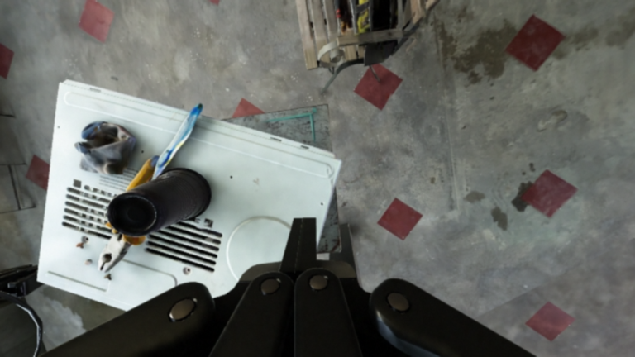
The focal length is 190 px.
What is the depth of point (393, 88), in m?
1.269
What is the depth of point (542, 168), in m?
1.232
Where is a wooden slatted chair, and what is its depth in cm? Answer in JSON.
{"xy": [350, 39], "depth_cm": 69.1}
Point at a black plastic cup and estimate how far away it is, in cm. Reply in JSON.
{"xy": [178, 187], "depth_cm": 22.7}
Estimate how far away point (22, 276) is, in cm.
35.6
